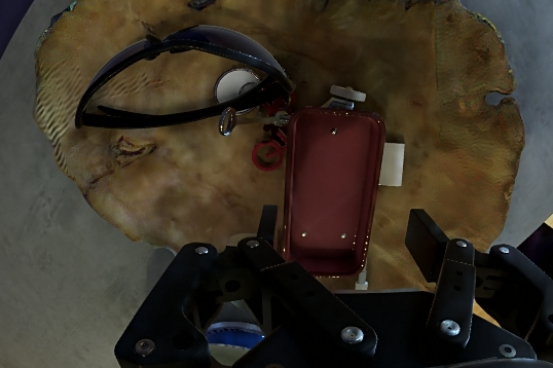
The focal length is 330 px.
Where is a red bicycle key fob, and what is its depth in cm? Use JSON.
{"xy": [281, 150], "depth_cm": 20.6}
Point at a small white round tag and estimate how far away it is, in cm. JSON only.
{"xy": [231, 83], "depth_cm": 18.9}
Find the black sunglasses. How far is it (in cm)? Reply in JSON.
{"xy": [258, 54], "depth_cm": 16.2}
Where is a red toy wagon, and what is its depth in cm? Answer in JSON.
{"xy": [314, 211], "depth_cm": 19.6}
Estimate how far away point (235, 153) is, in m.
0.209
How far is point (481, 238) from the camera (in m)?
0.193
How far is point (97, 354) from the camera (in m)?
0.293
